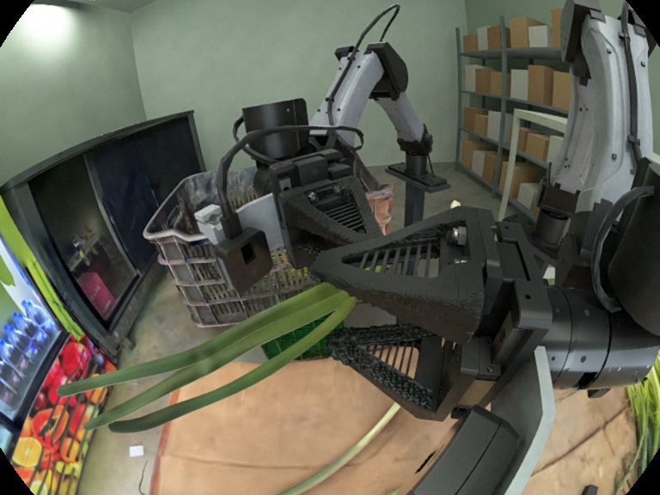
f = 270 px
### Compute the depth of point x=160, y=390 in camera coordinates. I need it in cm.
About 8.9 cm.

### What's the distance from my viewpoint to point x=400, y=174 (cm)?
Estimated at 74.4 cm.

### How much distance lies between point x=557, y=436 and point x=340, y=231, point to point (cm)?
That's roughly 36.5 cm.

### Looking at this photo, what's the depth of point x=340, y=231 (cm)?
About 17.4 cm from the camera.

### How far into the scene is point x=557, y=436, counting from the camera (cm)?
Close to 17.9 cm.

